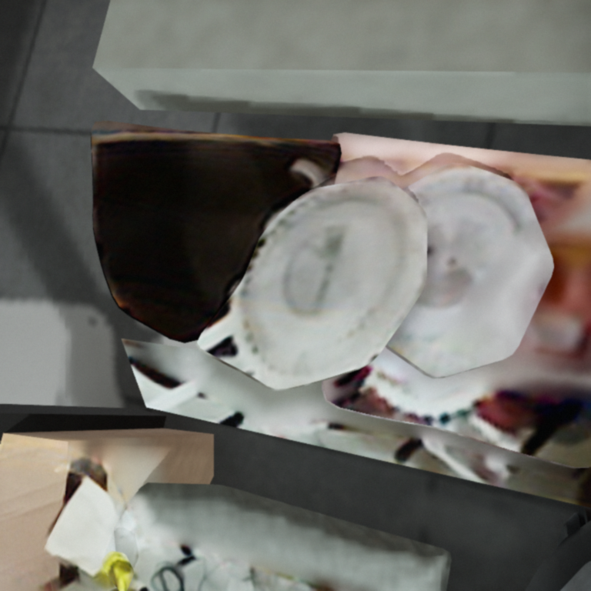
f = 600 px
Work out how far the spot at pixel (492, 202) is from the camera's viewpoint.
~19.8 cm.
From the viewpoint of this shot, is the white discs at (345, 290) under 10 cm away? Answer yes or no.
No.
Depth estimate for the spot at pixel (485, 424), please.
~20.3 cm.
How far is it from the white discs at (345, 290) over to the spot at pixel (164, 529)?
~48.2 cm.
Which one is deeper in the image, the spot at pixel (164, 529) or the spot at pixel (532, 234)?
The spot at pixel (164, 529).
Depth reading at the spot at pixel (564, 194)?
~20.6 cm.
